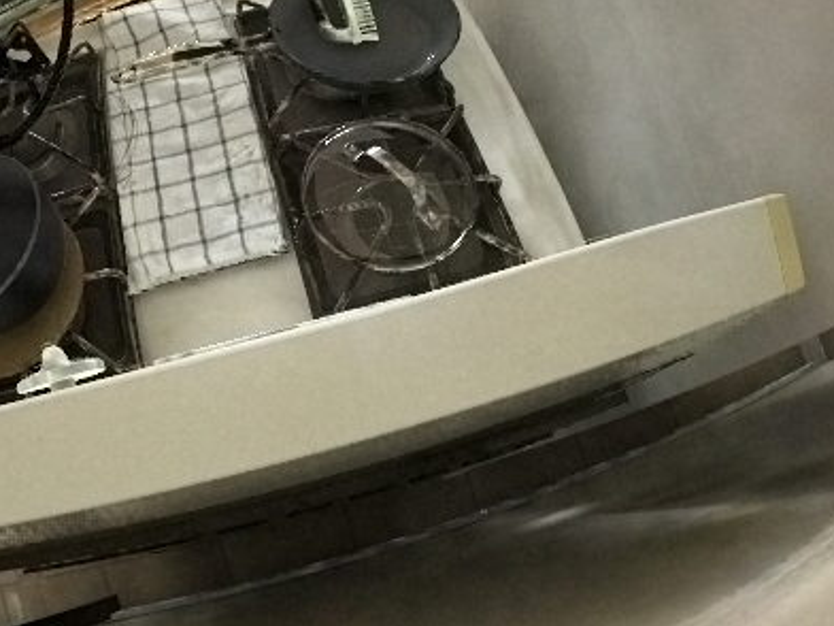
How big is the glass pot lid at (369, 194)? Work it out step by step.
Actual size ≈ 17.0 cm
Edges: (300, 194), (478, 194)
Apparent size = 478 − 300 = 178 px
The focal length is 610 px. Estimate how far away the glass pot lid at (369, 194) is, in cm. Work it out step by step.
Distance = focal length × actual size / apparent size = 610 × 17.0 / 178 = 58.3 cm
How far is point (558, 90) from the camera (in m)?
0.612
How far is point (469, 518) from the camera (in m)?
1.295
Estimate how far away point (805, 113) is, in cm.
30.2
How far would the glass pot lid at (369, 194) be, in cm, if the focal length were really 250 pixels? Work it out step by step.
Distance = focal length × actual size / apparent size = 250 × 17.0 / 178 = 23.9 cm
